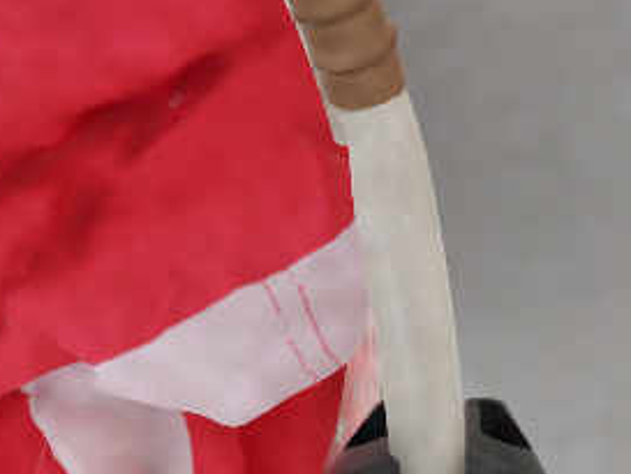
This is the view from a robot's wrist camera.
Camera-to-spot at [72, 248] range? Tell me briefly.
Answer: 28 centimeters, roughly.
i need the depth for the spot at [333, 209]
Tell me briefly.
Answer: 25 centimeters from the camera.
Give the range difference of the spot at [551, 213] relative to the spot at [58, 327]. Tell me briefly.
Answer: Looks like 17 centimeters.
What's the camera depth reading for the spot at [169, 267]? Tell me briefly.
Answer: Maybe 26 centimeters.
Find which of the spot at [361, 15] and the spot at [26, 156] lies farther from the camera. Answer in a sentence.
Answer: It would be the spot at [26, 156].
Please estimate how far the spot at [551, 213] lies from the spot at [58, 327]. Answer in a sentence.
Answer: It's about 21 centimeters.
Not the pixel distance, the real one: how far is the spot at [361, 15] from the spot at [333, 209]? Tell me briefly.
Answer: Approximately 8 centimeters.
